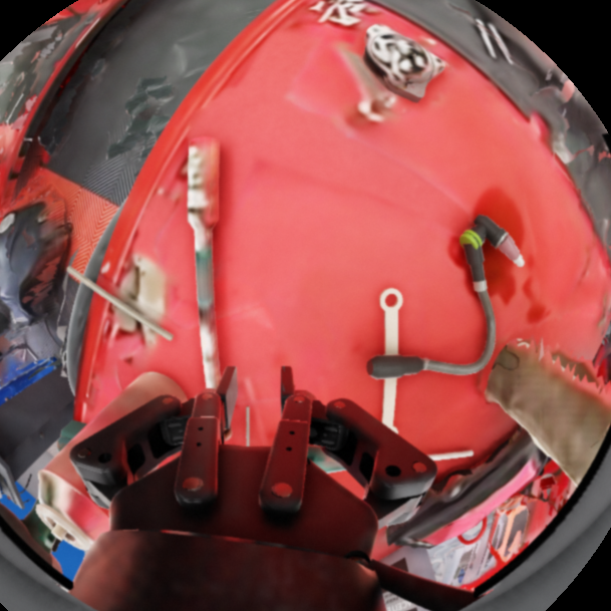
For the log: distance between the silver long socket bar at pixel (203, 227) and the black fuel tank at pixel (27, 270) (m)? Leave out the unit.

0.925

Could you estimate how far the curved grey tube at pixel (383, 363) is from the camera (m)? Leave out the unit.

0.191

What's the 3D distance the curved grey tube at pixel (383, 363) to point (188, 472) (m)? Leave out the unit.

0.159

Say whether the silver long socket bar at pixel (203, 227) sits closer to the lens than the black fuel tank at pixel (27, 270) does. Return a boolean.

True

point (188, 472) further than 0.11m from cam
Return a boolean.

False

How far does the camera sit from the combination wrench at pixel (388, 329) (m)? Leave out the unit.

0.207

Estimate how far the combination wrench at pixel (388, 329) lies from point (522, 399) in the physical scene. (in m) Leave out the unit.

0.140

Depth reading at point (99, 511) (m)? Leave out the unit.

0.079

